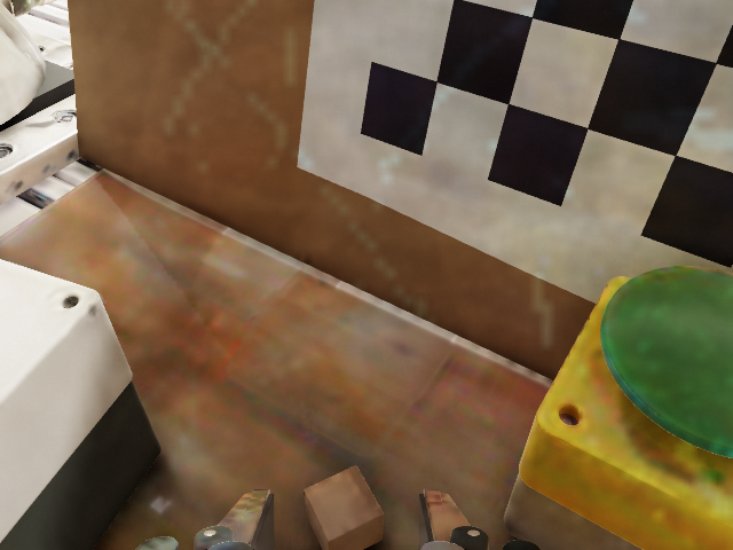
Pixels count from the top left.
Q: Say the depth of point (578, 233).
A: 23.2cm
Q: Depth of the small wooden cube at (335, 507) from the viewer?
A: 20.3cm
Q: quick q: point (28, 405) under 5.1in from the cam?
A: no
